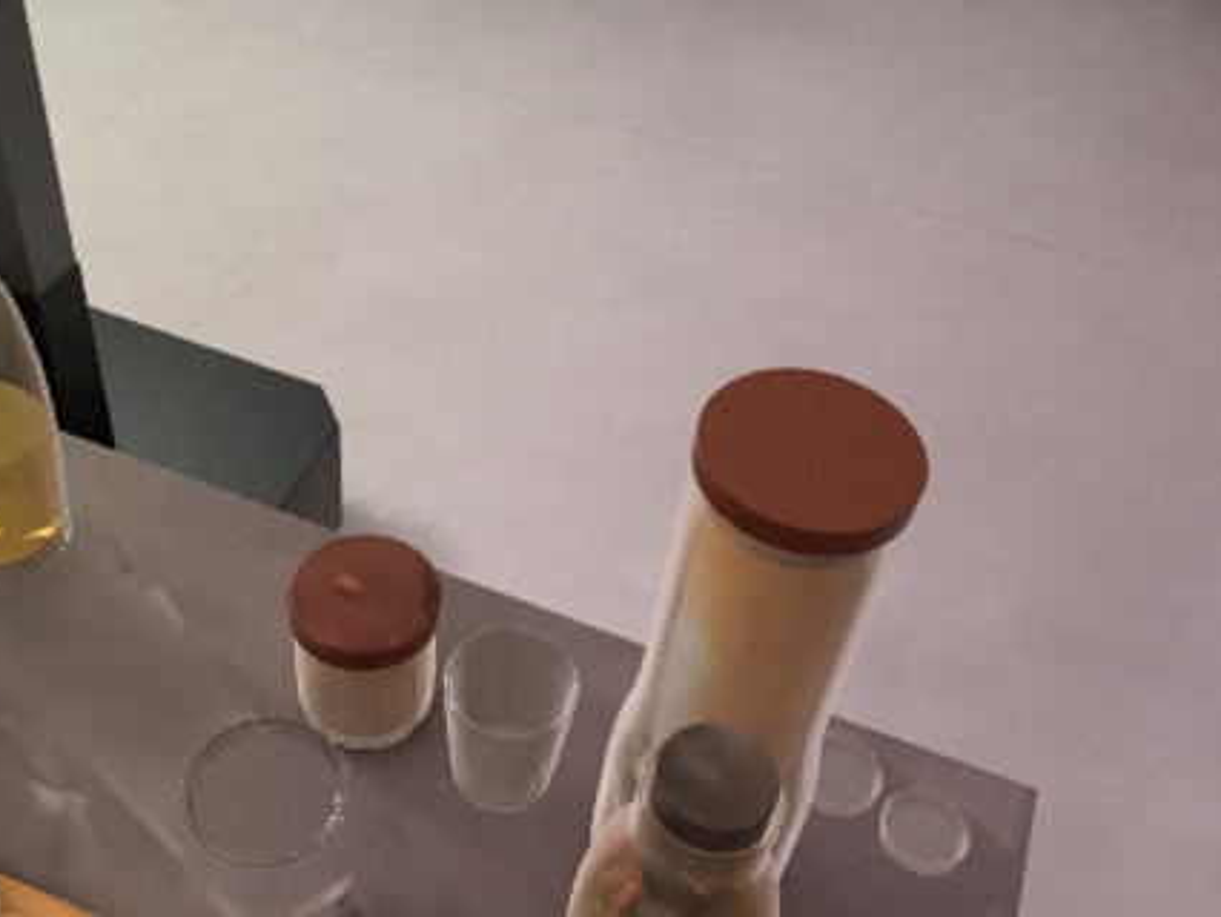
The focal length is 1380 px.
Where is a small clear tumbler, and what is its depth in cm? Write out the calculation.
Pixel: (497, 763)
Opposite edges: (511, 628), (511, 810)
Span in pixels = 810 − 628 = 182 px
True span ≈ 11.0 cm
Depth = focal length × true span ÷ span in pixels = 1380 × 11.0 ÷ 182 = 83.4 cm
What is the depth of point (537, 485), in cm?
221.7
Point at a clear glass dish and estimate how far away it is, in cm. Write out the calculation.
Pixel: (270, 763)
Opposite edges: (206, 850), (323, 734)
Span in pixels = √((323 − 206)² + (850 − 734)²) = 165 px
True span ≈ 9.9 cm
Depth = focal length × true span ÷ span in pixels = 1380 × 9.9 ÷ 165 = 82.8 cm
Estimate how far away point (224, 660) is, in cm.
89.1
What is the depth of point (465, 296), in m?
2.534
